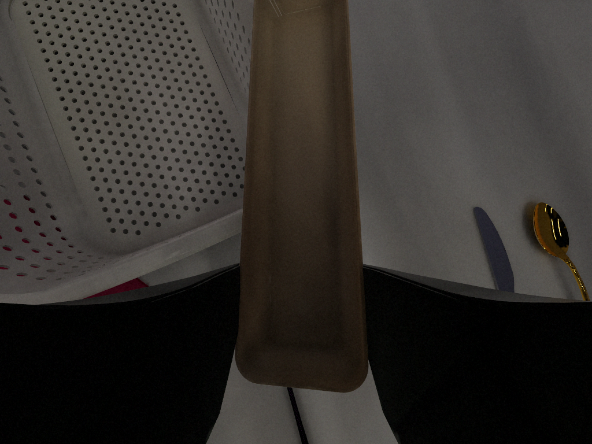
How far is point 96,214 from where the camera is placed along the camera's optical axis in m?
0.197

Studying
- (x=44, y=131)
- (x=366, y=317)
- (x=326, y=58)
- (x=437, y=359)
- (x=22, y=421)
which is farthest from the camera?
(x=44, y=131)

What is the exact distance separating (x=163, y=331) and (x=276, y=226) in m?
0.070

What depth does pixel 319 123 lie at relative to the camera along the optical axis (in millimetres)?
114

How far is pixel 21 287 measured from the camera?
120 millimetres

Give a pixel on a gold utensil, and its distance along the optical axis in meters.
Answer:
[556, 242], 0.244 meters

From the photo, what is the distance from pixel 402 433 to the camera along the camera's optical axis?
0.058 metres

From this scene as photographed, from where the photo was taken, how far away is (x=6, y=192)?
0.157 metres

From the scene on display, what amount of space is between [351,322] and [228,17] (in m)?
0.244

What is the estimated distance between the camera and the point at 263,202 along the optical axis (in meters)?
0.107

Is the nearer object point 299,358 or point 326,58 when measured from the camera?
point 299,358

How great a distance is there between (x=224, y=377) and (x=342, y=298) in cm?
5.3

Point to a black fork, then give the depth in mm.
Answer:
(296, 411), 189 mm

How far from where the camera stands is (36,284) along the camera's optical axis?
0.124 metres

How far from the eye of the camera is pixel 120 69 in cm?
21.3

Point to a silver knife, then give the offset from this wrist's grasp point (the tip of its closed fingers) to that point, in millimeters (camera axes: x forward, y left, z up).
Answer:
(496, 245), offset (139, -221, -9)

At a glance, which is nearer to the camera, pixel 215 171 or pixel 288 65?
pixel 288 65

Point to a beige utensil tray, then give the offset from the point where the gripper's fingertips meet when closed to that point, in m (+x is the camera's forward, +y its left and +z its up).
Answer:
(295, 330), offset (-0.003, 0.001, -0.031)

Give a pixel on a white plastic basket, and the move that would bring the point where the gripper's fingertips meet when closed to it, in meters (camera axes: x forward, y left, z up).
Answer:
[33,111], offset (0.101, 0.245, 0.121)

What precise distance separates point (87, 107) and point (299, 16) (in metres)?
0.216

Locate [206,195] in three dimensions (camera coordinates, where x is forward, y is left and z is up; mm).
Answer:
(209, 87, 26)

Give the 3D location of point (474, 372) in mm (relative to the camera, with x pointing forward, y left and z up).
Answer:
(35, -29, -24)
